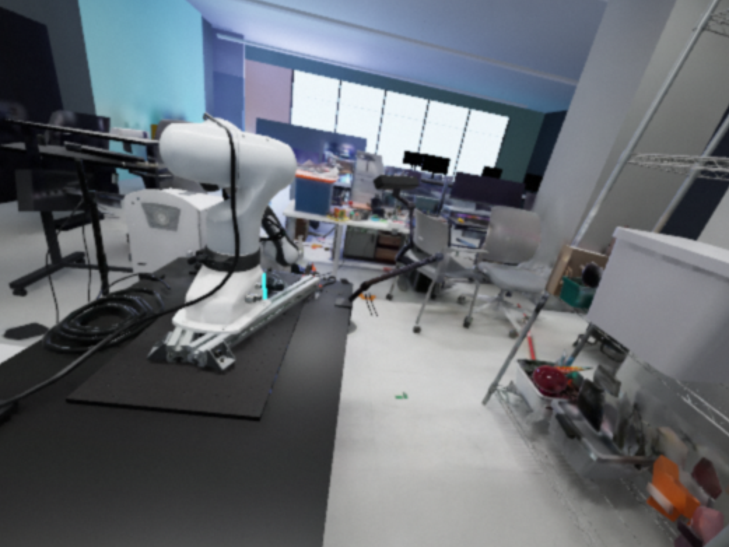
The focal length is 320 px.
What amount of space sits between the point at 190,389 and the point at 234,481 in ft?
0.659

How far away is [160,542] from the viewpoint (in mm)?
375

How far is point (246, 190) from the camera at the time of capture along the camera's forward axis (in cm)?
68.0

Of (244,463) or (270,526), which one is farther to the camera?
(244,463)

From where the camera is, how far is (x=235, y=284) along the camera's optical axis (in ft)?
2.298

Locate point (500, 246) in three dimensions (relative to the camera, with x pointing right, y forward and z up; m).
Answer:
(1.160, 2.633, 0.220)

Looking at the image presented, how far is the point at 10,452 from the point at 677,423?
201.2 cm

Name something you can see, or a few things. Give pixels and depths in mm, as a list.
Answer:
- chair (512,242): 2628 mm

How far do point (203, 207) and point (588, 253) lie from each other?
1553 mm

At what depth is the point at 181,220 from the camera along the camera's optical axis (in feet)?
4.017

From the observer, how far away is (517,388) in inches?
61.68

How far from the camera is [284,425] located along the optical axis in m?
0.546

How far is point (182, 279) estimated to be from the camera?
38.45 inches

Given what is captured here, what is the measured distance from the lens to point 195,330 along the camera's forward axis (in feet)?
2.171

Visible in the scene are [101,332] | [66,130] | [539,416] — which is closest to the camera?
[101,332]

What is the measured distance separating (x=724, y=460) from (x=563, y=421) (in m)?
0.562

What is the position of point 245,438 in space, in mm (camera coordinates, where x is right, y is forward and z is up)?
(-190, 514, -268)

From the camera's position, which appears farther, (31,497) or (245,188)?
(245,188)
